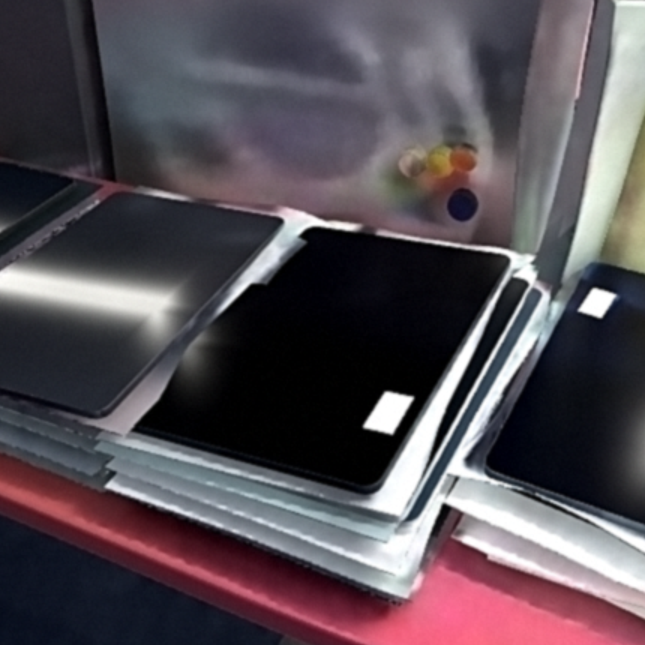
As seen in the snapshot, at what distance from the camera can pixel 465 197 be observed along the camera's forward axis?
2.588 ft

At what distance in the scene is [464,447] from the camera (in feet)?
1.84

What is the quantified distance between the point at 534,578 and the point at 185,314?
0.30 m

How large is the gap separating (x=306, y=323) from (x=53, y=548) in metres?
1.05

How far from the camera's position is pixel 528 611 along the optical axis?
0.52 m

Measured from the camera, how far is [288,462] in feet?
1.68

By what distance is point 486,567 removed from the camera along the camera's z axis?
543 millimetres

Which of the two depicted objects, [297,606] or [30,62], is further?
[30,62]

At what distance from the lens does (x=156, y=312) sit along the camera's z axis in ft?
2.11

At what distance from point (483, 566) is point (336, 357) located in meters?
0.16

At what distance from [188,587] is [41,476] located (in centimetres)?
13.6

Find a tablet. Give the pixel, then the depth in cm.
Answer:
[162,261], 70.3 cm

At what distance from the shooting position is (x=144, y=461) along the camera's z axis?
551 millimetres

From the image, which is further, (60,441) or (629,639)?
(60,441)

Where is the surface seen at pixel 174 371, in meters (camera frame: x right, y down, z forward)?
(-0.099, 0.033, 0.598)

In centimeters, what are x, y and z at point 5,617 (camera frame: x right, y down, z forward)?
(-49.5, 46.0, 139.4)

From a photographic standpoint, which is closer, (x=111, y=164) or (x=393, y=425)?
(x=393, y=425)

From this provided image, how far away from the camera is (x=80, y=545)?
0.58 m
